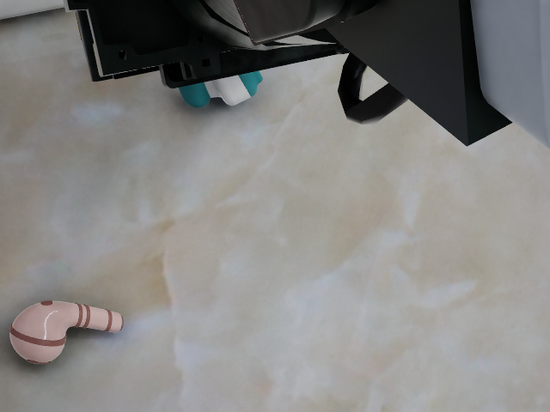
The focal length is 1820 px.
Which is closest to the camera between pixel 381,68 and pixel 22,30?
Pixel 381,68
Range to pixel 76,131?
About 584 mm
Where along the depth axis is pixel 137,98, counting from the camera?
About 593 mm
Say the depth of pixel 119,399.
About 523 mm
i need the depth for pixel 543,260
About 552 mm
